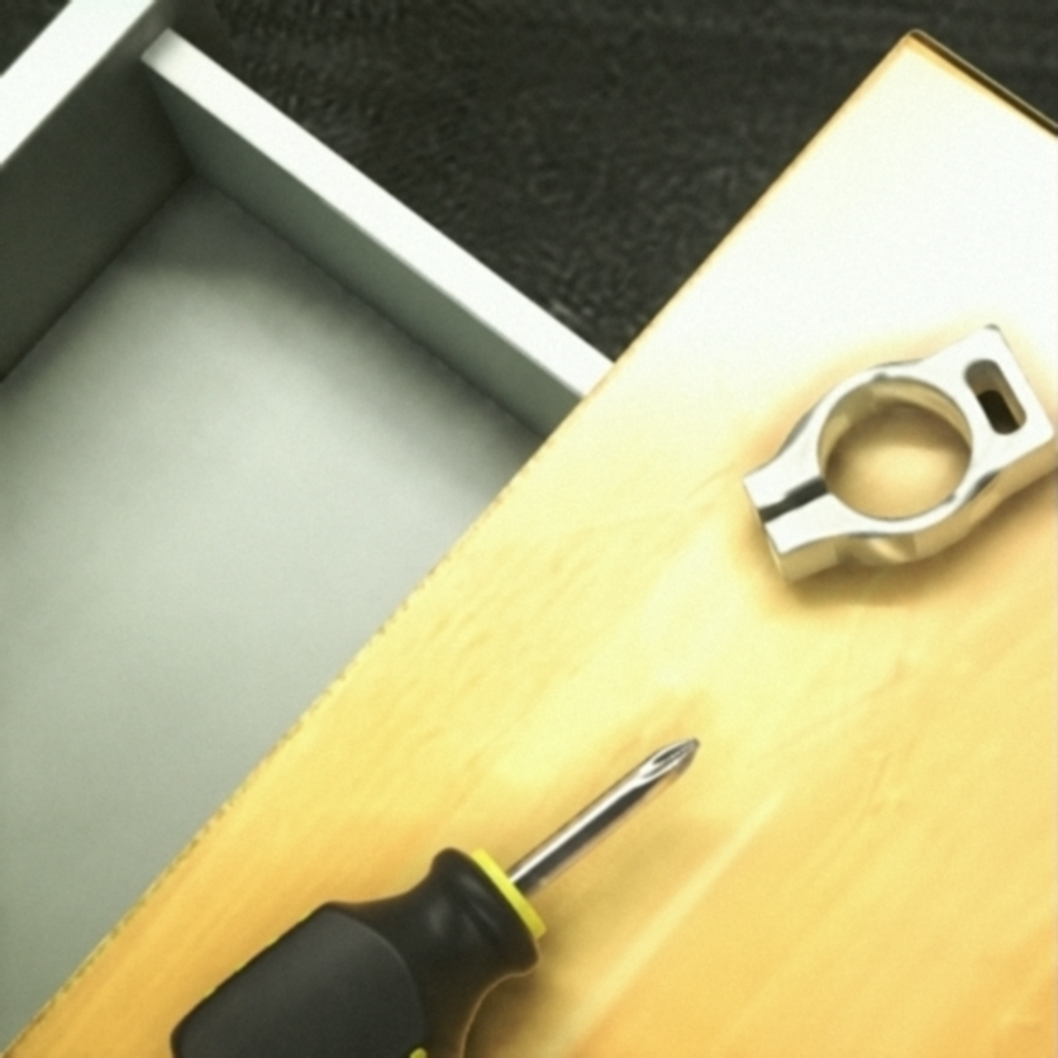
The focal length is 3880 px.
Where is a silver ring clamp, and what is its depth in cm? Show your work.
Pixel: (999, 471)
Endpoints: (762, 531), (1034, 394)
Size in pixels = sqrt((1034 - 762)**2 + (531 - 394)**2) = 305 px
Actual size ~ 5.1 cm
Depth = focal length * actual size / size in pixels = 3880 * 5.1 / 305 = 64.9 cm
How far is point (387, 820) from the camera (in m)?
0.65
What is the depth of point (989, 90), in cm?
68.9
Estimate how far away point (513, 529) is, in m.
0.67
